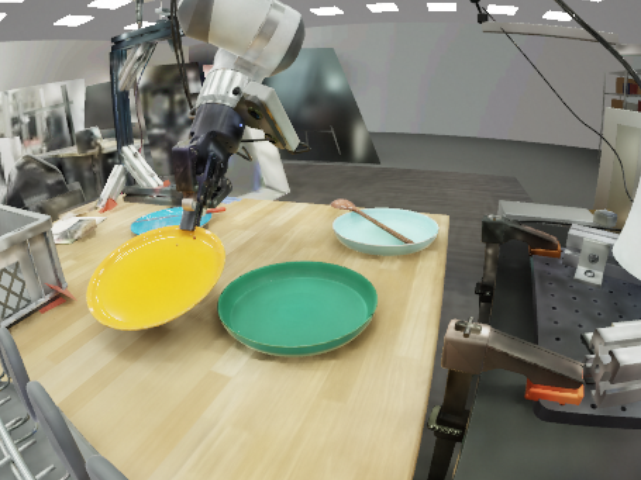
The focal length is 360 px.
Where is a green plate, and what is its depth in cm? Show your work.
Pixel: (314, 301)
Endpoints: (217, 308), (375, 308)
Span in the image = 375 - 217 = 158 px
True span: about 18.3 cm
Depth = focal length * true span / span in the image = 360 * 18.3 / 158 = 41.7 cm
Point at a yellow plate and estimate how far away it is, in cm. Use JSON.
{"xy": [137, 285], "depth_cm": 36.4}
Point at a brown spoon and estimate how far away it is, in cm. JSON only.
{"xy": [350, 204], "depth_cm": 70.4}
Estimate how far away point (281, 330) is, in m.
0.376
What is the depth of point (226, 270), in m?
0.513
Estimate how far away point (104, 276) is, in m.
0.377
